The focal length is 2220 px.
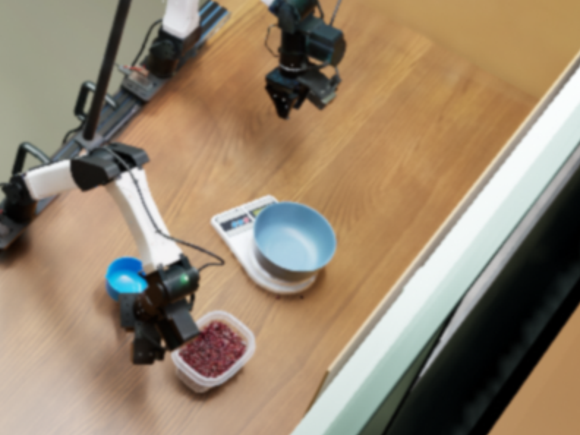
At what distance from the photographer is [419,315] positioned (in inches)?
106.63

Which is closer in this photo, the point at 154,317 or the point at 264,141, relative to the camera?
the point at 154,317

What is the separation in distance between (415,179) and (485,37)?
38.8 cm

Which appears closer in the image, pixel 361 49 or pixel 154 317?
pixel 154 317

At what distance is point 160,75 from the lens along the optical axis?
4.547 m

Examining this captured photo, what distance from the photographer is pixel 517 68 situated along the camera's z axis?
189.74 inches

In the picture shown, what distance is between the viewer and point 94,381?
4119 mm

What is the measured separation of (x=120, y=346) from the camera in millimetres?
4182

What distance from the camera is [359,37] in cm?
482.7

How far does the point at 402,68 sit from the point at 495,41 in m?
0.209

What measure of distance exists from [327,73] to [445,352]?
1.001m

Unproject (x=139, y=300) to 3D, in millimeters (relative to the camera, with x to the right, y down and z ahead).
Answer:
(-269, 150, 3979)

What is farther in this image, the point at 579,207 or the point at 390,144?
the point at 390,144

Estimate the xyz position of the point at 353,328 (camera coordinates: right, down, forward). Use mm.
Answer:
(125, 218, 4351)

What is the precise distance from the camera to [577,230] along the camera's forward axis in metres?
4.173

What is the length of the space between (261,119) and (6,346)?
814 millimetres

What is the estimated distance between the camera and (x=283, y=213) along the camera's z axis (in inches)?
172.29
